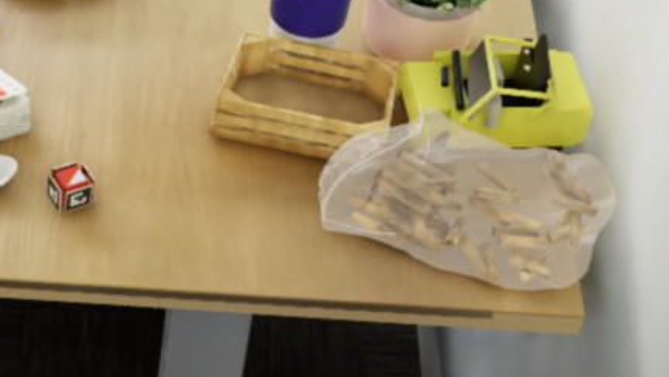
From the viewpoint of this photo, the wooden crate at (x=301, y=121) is 1.87 m away.
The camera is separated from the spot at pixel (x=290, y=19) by 1.92 m.
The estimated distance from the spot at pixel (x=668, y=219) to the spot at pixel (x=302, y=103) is 0.42 m.
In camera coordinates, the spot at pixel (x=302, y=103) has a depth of 1.95 m.
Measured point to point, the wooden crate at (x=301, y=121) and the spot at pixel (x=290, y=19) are 0.12 m apart.
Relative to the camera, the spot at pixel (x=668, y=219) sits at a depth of 1.72 m.
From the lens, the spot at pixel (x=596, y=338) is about 1.93 m away.
